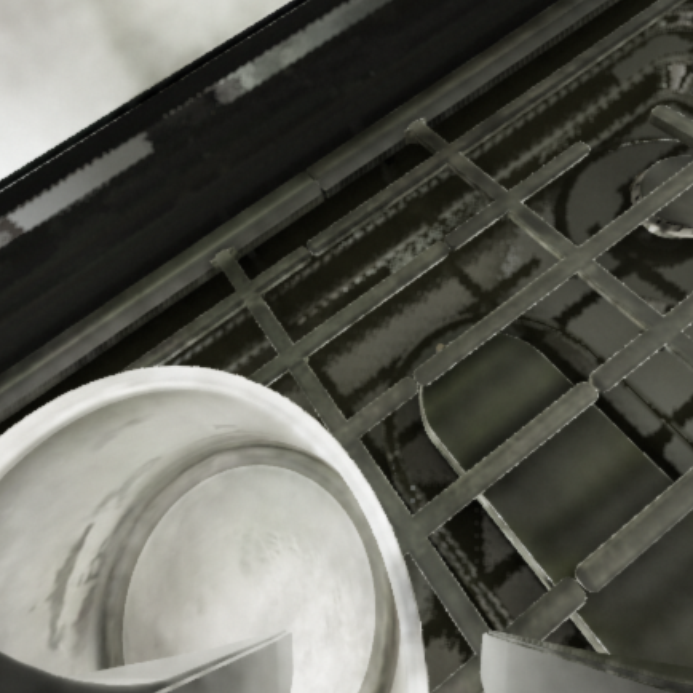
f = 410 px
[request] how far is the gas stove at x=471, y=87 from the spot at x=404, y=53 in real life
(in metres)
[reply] 0.049 m
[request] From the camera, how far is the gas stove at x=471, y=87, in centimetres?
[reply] 26.2 cm
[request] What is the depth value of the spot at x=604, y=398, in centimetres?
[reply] 22.9 cm
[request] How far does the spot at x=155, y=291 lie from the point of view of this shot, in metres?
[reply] 0.251 m
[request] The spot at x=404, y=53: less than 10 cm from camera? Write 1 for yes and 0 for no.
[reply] 0
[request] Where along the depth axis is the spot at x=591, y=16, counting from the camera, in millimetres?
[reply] 272 mm
